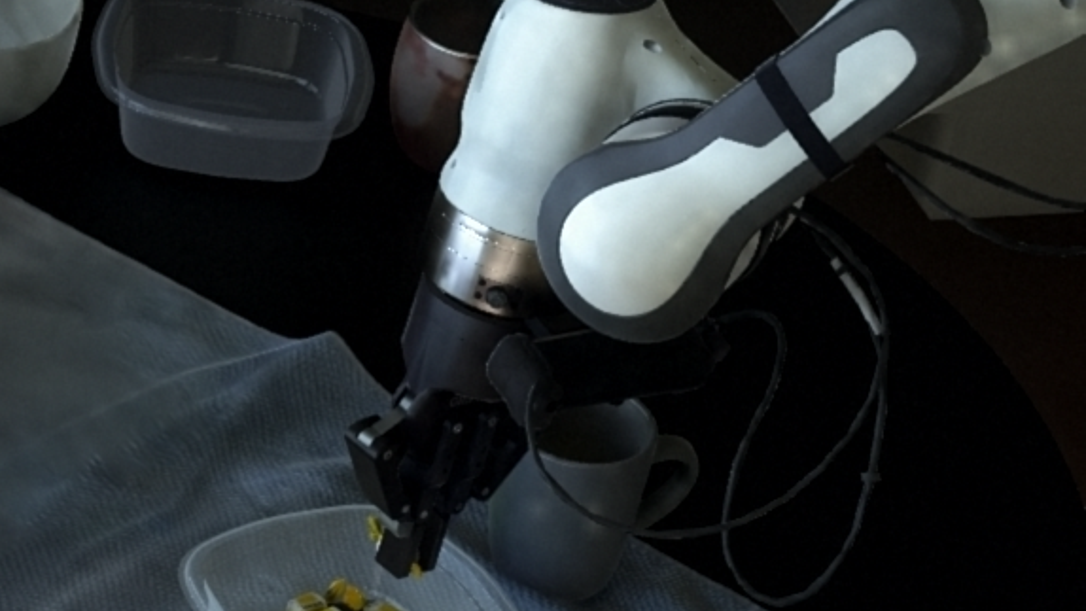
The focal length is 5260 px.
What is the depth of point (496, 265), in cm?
271.0
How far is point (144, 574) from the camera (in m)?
2.951
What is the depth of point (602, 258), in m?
2.583
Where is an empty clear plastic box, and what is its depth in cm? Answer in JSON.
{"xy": [184, 40], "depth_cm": 341.3}
